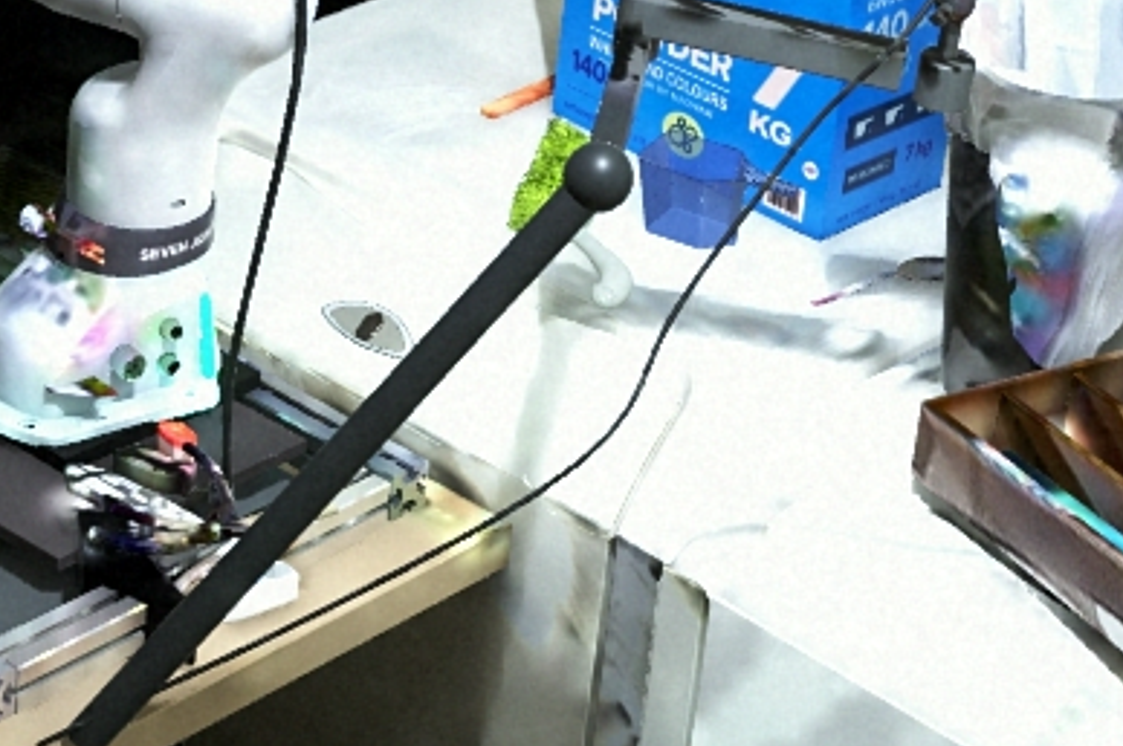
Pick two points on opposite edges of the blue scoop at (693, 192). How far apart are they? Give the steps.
Actual span ≈ 8.7 cm
Edges: (677, 242), (710, 141)
Apparent span = √((710 − 677)² + (242 − 141)²) = 106 px
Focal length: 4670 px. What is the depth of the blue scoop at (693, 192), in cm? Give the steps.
Distance = focal length × actual span ÷ apparent span = 4670 × 8.7 ÷ 106 = 383.3 cm
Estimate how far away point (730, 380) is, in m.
3.510
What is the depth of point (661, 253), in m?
3.647
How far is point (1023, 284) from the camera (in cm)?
341.9
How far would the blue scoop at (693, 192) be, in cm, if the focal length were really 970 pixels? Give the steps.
Distance = focal length × actual span ÷ apparent span = 970 × 8.7 ÷ 106 = 79.6 cm
